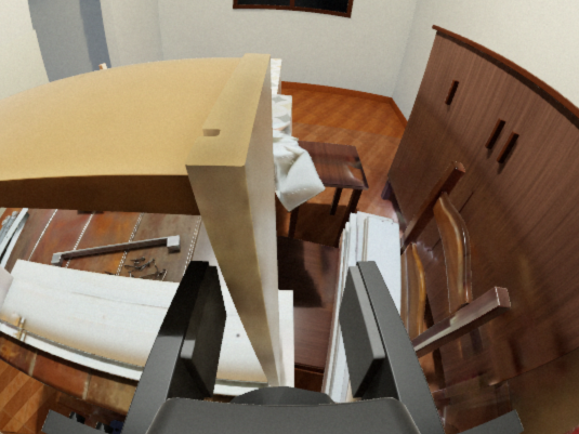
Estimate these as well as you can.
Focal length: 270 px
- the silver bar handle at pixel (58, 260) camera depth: 37.8 cm
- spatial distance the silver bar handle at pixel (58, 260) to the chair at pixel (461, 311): 74.3 cm
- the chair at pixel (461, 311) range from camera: 37.4 cm
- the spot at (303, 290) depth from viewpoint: 75.4 cm
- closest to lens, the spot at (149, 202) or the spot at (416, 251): the spot at (149, 202)
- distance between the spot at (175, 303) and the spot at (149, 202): 3.0 cm
